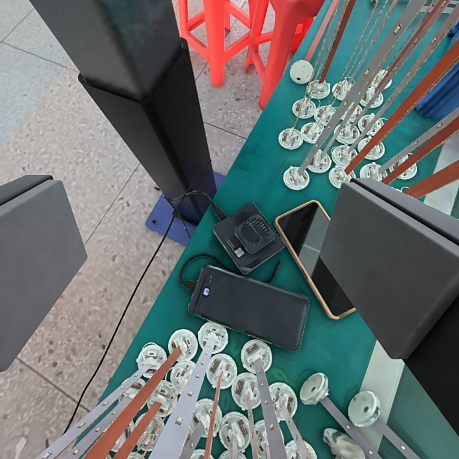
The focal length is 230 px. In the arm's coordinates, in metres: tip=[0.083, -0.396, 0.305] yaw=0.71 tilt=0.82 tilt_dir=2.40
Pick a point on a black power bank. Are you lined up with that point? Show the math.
Black power bank: pixel (256, 310)
Going straight down, the gripper lands at: (230, 277)
Offset right in the image: about 0.035 m
Offset up in the image: about -0.044 m
Image right, in the arm's axes = (cos(yaw), sin(yaw)) = (cos(0.71), sin(0.71)) = (0.758, 0.652)
Image up, in the arm's axes = (-sin(yaw), cos(yaw)) = (-0.652, 0.758)
Move = offset right * image right + offset up * image up = 0.035 * (0.758, 0.652) + (-0.044) * (-0.652, 0.758) = (0.055, -0.011) m
New position = tip + move = (0.083, -0.396) + (0.055, -0.011) = (0.138, -0.407) m
Distance to move = sqrt(0.055^2 + (-0.011)^2) = 0.056 m
Lined up (within 0.02 m)? 0.056 >= 0.02, so no
